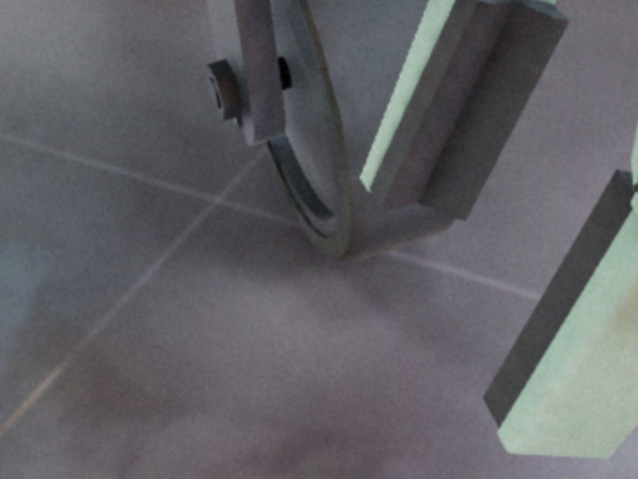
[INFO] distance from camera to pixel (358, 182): 393 millimetres
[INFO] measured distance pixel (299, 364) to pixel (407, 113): 211 millimetres
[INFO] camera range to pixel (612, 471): 400 millimetres
